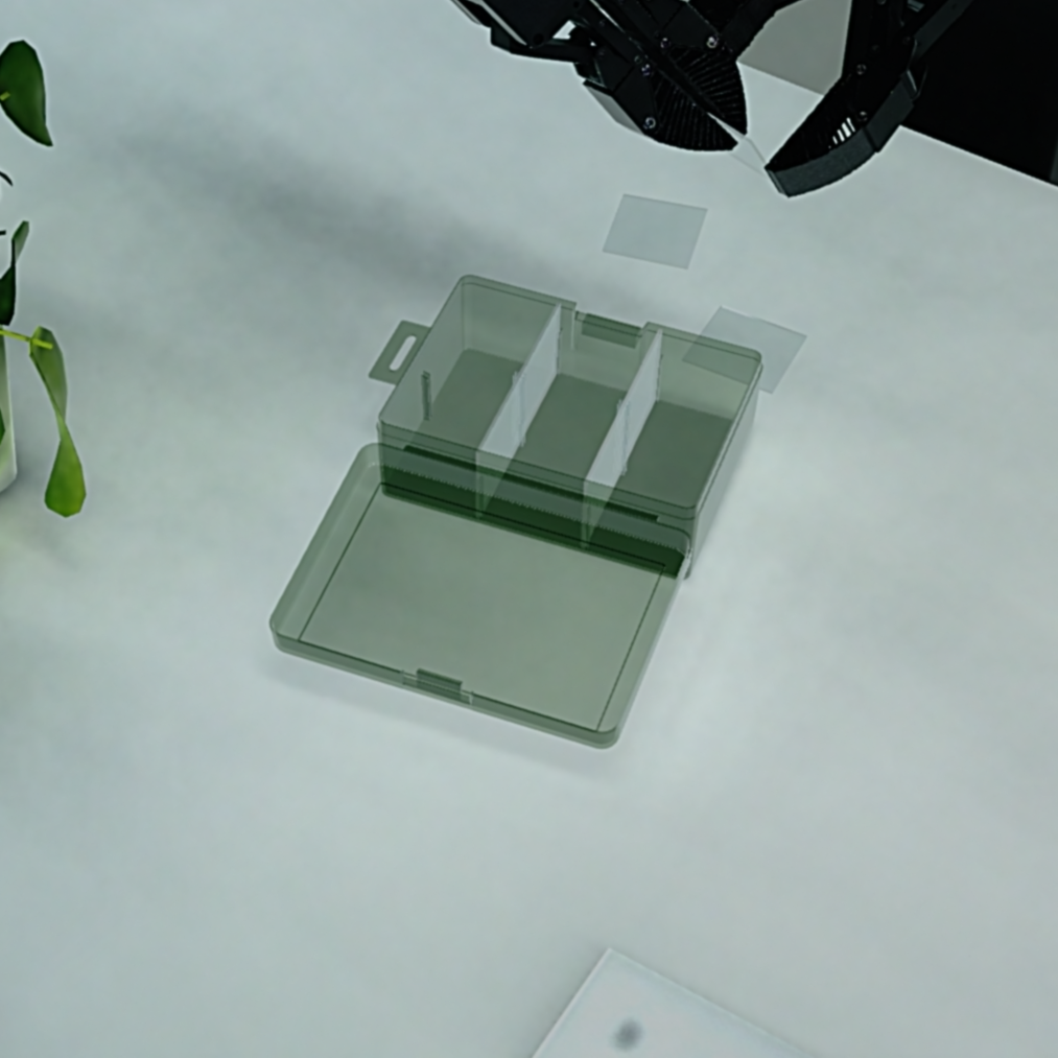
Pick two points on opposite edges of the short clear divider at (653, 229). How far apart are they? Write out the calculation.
Real size ≈ 4.7 cm
Endpoints: (613, 221), (697, 239)
Size in pixels = √((697 - 613)² + (239 - 221)²) = 86 px
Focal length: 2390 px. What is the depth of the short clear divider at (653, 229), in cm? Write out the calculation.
Depth = focal length · real size / size in pixels = 2390 · 4.7 / 86 = 130.6 cm
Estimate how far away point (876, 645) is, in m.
1.095
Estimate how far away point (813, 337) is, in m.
1.242
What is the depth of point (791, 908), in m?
0.991
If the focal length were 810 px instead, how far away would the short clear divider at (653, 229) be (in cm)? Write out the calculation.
Depth = focal length · real size / size in pixels = 810 · 4.7 / 86 = 44.3 cm
